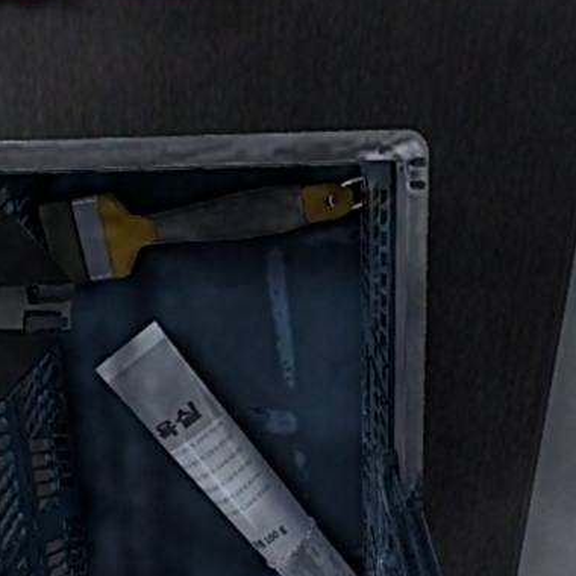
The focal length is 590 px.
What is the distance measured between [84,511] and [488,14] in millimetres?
378

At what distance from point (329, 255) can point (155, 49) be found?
5.71 inches

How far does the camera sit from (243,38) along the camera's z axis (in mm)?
327

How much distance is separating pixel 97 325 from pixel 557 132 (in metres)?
0.284

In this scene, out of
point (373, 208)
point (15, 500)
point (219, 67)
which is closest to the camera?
point (373, 208)

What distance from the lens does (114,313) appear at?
13.82 inches

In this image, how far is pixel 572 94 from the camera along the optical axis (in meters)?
0.326

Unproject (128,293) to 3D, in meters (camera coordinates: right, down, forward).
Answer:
(-0.092, 0.004, 0.348)

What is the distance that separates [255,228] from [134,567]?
0.785ft

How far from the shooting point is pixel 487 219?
340mm

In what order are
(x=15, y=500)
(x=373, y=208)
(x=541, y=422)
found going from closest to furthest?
(x=373, y=208)
(x=15, y=500)
(x=541, y=422)

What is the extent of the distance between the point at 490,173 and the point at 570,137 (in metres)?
0.048

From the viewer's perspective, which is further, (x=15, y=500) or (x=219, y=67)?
(x=219, y=67)

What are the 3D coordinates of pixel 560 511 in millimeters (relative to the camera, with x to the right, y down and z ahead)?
(159, 130, 332)

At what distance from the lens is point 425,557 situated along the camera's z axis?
0.181 meters

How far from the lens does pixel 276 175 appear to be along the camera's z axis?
0.332 m

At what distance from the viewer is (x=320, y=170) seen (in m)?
0.331

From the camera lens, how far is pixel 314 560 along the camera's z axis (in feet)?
1.119

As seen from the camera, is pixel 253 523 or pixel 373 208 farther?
pixel 253 523

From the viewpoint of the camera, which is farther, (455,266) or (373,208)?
(455,266)

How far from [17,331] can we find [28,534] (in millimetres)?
220

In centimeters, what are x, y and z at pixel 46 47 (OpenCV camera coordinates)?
(-12.9, -12.8, 33.2)

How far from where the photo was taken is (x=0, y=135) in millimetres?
341
